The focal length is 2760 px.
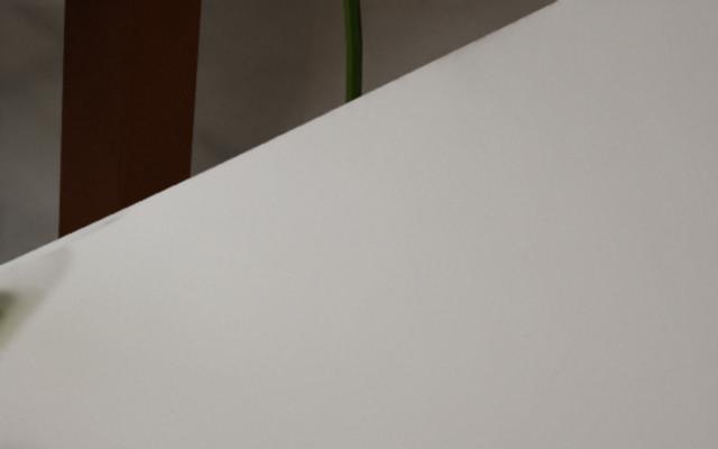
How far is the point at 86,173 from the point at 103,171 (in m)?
0.013

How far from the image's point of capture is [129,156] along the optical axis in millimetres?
1111

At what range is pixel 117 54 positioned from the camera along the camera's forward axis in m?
1.081

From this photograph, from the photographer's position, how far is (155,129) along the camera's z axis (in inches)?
43.88

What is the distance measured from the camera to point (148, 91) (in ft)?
3.604

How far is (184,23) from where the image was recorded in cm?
109.2

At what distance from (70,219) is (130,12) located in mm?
125

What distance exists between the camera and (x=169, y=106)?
111.3 centimetres

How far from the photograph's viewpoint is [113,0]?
1068 mm

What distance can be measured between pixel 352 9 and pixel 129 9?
0.259m

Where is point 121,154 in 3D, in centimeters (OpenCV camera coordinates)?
(-9.5, -2.8, 110.9)

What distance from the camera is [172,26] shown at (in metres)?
1.088

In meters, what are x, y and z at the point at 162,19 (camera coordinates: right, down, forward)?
(-0.077, -0.080, 1.081)

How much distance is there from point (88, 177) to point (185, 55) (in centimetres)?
7.1

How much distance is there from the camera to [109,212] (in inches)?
44.57

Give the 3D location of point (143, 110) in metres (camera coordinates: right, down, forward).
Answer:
(-0.086, -0.045, 1.102)
